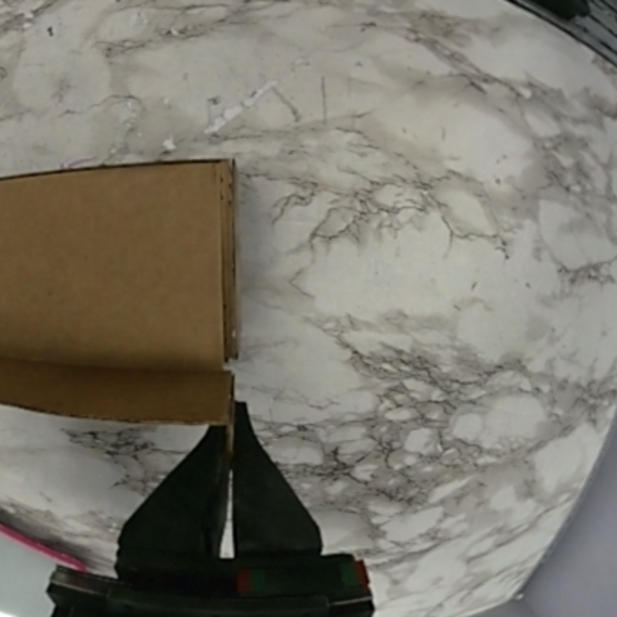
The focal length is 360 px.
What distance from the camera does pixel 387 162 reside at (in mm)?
206

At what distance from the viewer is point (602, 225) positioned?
25.4 cm

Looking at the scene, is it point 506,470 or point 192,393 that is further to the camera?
point 506,470

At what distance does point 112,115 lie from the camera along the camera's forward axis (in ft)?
0.557

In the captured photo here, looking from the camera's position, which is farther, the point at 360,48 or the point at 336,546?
the point at 336,546

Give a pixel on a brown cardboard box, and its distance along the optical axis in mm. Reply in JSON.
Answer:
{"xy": [61, 299], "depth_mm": 136}

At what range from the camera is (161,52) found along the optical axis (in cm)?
16.6

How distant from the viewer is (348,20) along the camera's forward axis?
182mm

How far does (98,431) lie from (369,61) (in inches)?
12.09

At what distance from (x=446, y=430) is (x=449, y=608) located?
1.080ft

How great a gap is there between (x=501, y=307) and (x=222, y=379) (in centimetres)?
20.6

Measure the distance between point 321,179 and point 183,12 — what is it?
143mm

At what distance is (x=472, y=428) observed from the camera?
0.263m

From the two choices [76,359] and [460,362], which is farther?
[460,362]

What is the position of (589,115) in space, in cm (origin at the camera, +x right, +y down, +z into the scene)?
(27.1, -15.8, 23.1)

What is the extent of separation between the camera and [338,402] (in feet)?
0.767

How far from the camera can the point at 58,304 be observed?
0.445 feet

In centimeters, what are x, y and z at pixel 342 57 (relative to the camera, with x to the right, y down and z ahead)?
(2.7, -15.4, 18.7)
